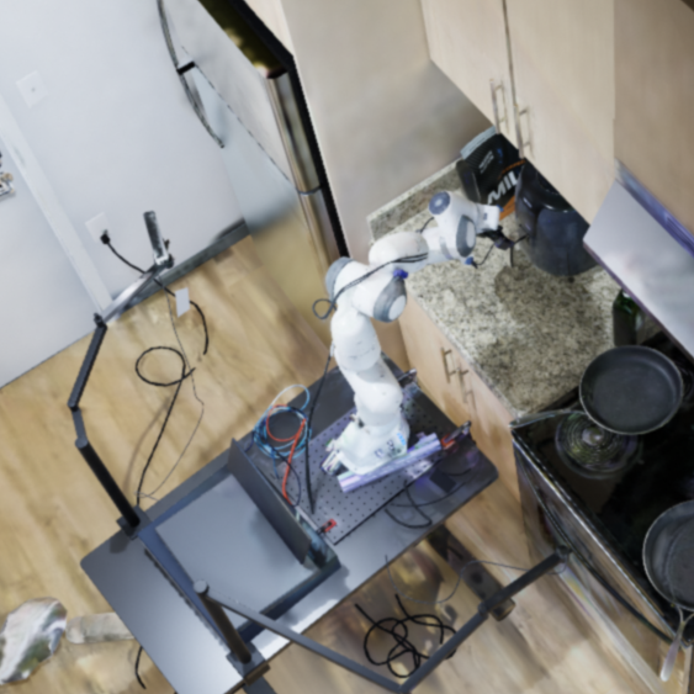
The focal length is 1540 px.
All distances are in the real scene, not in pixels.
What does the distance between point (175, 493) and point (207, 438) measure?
3.355ft

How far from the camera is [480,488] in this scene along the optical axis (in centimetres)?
432.6

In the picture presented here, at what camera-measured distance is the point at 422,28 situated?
13.545 ft

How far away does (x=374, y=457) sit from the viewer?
14.192 feet

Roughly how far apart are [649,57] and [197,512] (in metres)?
1.907

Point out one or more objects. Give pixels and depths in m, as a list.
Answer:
- frying pan (616, 398): 4.196 m
- fridge (284, 122): 4.137 m

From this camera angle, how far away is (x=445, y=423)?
4.450 metres

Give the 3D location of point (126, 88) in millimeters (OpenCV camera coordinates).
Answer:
(-714, -838, 5022)

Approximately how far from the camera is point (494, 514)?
515.7cm

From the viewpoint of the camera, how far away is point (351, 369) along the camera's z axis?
3979 millimetres

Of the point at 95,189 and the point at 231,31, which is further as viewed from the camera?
the point at 95,189

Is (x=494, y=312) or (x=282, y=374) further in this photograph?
(x=282, y=374)

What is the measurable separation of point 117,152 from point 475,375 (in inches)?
59.14

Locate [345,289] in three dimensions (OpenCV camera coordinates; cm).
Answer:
(-0.3, -14.3, 381.2)

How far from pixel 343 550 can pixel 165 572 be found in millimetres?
509

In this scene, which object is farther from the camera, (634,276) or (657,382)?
(657,382)

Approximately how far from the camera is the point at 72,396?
13.389 ft

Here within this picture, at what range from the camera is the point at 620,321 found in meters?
4.217
